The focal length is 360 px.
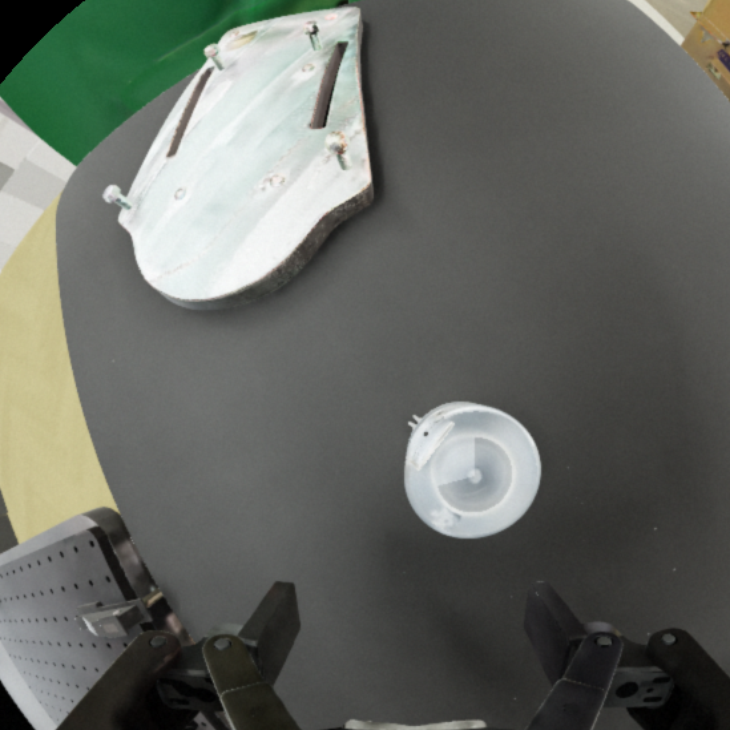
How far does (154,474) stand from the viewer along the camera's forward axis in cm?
21.5

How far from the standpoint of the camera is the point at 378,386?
19.7 cm

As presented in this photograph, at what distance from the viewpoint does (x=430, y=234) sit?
0.20m

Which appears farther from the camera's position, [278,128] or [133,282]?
[133,282]

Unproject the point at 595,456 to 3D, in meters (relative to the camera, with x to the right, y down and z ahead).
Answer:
(0.132, 0.050, 0.175)

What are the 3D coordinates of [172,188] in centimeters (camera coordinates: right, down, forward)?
(-13.4, -12.3, 20.8)

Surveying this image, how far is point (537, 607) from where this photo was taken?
0.09 metres

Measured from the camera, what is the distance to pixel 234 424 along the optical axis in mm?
208

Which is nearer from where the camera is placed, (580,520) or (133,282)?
(580,520)

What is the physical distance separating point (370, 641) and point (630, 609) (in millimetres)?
184

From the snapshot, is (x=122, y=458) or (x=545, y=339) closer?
(x=545, y=339)

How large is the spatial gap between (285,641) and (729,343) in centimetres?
31.3

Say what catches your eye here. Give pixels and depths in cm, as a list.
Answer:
- mounting plate (228, 238): 19.5 cm
- translucent white lid (487, 489): 13.6 cm

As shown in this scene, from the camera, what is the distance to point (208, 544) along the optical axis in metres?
0.20

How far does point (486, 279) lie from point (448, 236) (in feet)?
0.11

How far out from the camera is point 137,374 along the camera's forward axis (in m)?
0.22

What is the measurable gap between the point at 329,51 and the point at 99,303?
25.4cm

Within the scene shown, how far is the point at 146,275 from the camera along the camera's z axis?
0.667 feet
